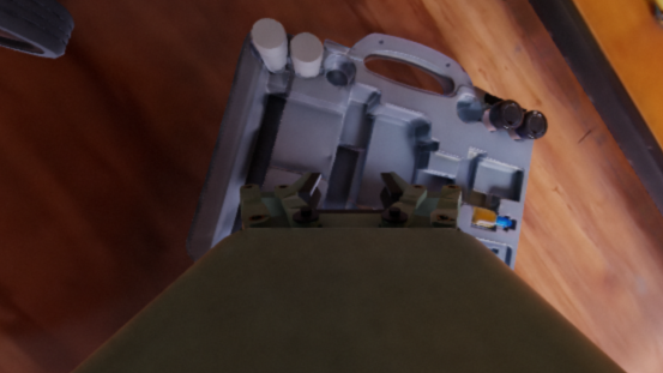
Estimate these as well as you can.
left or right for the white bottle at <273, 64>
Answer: left
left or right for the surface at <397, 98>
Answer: right
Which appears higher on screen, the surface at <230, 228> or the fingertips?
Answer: the fingertips
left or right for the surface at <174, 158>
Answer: left
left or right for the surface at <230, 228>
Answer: left
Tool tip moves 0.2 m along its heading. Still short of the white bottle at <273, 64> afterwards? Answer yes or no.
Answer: no
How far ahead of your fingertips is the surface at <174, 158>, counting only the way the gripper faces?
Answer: 10.3 cm
